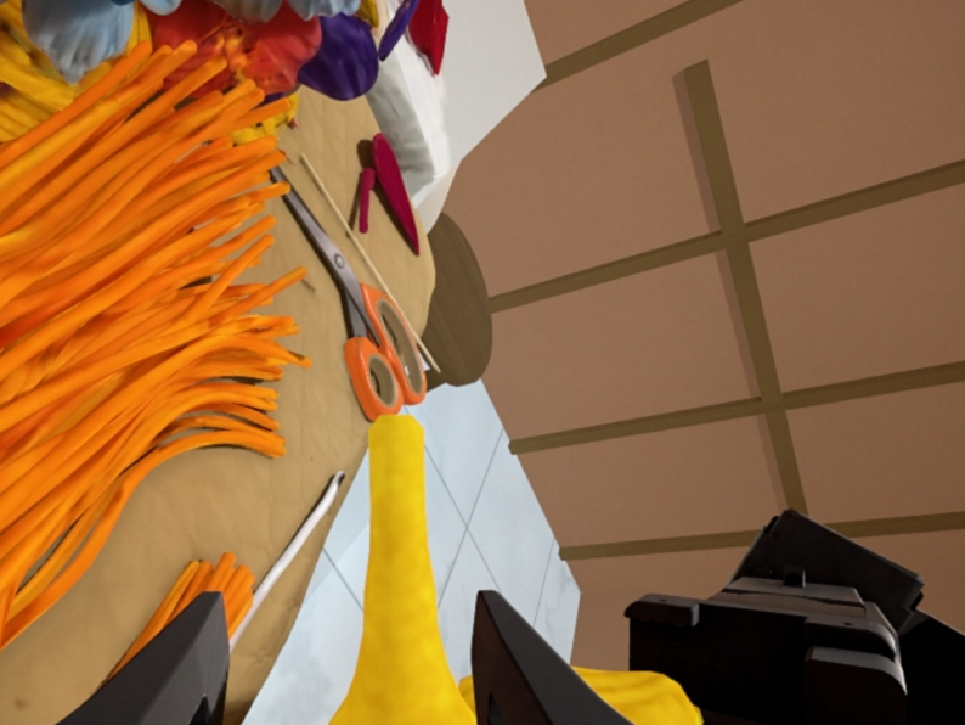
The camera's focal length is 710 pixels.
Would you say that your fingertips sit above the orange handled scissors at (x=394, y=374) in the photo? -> No.
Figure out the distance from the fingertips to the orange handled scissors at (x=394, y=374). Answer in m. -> Measured at the fingertips, my distance to the orange handled scissors at (x=394, y=374) is 0.428m.
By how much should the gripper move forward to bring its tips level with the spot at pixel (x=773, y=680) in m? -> The forward distance from the fingertips along the gripper's axis to the spot at pixel (x=773, y=680) is 0.049m.
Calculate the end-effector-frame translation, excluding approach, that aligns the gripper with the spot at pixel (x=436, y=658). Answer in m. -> The in-plane displacement between the gripper axis and the spot at pixel (x=436, y=658) amounts to 0.014m to the right and 0.015m down.
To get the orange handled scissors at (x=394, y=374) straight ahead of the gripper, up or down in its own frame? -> In the gripper frame, pointing straight at the orange handled scissors at (x=394, y=374) requires the gripper to move down.
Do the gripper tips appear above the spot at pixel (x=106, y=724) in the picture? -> Yes.
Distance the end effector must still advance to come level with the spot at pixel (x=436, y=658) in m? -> The forward offset of the spot at pixel (x=436, y=658) from the gripper's fingertips along the gripper's pointing direction is 0.006m.
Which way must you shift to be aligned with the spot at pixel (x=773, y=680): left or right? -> The spot at pixel (x=773, y=680) is positioned to the gripper's right.
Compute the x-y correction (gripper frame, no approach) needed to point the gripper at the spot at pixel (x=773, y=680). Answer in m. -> The alignment correction needed for the spot at pixel (x=773, y=680) in the gripper's own frame is 0.111m to the right and 0.074m down.
